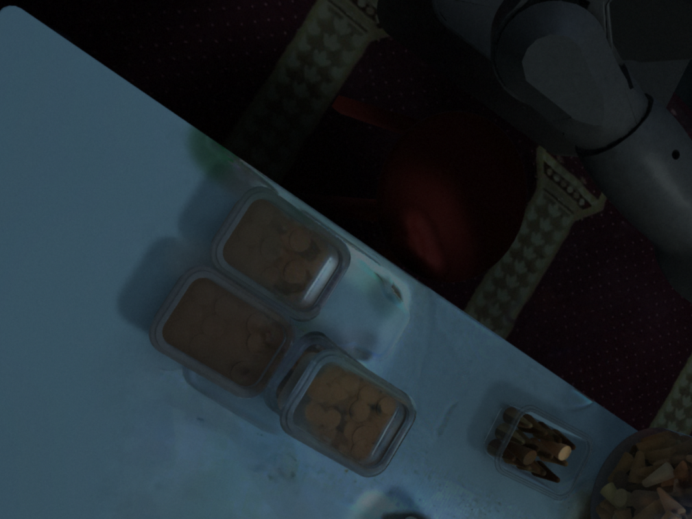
Looking at the filled container located at (220, 345) and the red stool located at (461, 212), the camera sits closer to the filled container.
Taking depth into account, the filled container located at (220, 345) and the red stool located at (461, 212) are 63.4 centimeters apart.
As for the point at (418, 125) and the point at (606, 137), the farther away is the point at (418, 125).
The point at (464, 266) appears at a camera distance of 132.8 centimeters.
The point at (646, 155) is at a depth of 91.8 centimeters.
Measured from the camera, the point at (354, 368) is 75.7 centimeters away.
